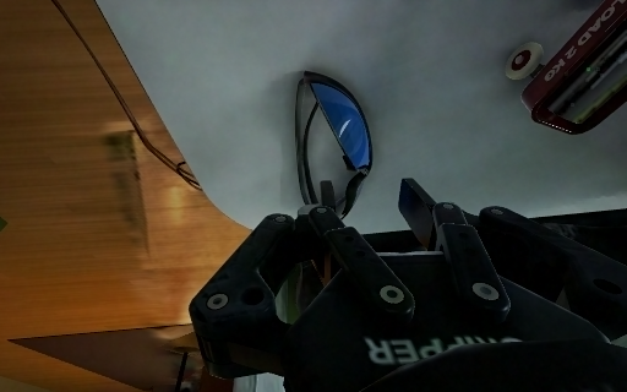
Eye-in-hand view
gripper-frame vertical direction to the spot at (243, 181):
down
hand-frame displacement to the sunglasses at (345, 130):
left by 1.1 centimeters, up by 3.5 centimeters, forward by 1.7 centimeters
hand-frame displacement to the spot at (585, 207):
right by 26.4 centimeters, down by 6.7 centimeters, forward by 10.0 centimeters
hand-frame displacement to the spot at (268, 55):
left by 5.9 centimeters, up by 7.7 centimeters, forward by 3.2 centimeters
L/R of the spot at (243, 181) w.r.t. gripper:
left
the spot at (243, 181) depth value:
23.9 centimeters
